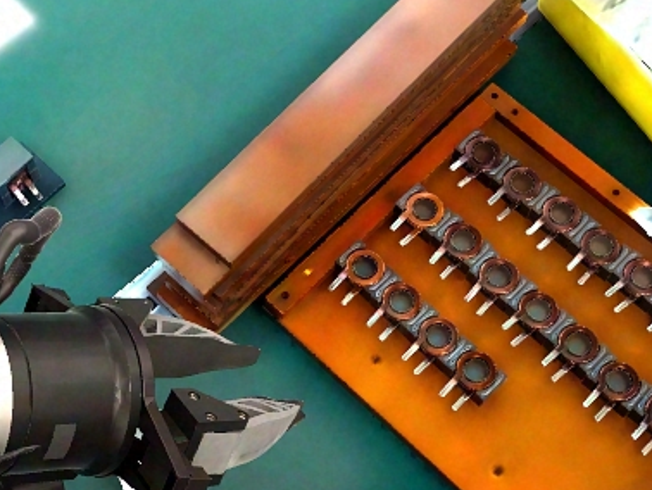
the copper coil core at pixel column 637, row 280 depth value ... 81.0 cm
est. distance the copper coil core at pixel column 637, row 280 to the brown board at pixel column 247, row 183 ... 25.7 cm
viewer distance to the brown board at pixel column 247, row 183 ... 76.1 cm
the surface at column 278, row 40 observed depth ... 90.4 cm
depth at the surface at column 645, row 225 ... 82.9 cm
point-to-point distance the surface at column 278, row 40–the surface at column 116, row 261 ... 20.5 cm
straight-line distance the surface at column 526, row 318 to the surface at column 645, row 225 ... 10.5 cm
